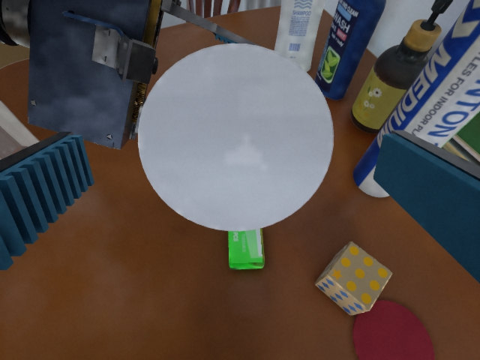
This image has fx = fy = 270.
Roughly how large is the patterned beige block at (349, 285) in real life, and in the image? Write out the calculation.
Actual size ~ 7.3 cm
Opposite edges: (336, 303), (372, 256)
Size in pixels = sqrt((372 - 336)**2 + (303 - 256)**2) = 59 px
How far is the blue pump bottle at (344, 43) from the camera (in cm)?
44.8
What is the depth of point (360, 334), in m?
0.320
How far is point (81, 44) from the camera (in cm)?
20.0
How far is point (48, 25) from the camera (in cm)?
19.3
